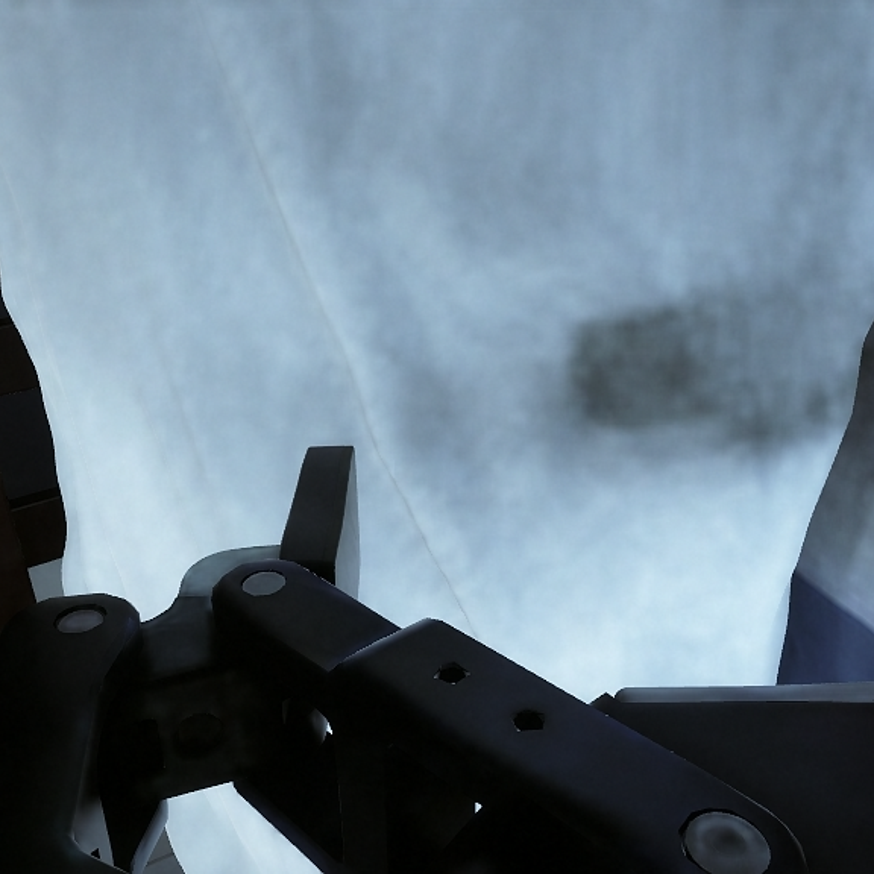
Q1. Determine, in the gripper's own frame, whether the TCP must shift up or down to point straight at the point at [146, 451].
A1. down

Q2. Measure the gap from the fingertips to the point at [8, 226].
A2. 9.2 inches

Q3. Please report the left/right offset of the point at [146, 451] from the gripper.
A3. left: 4.1 inches

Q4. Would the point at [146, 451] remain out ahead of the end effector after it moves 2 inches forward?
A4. yes

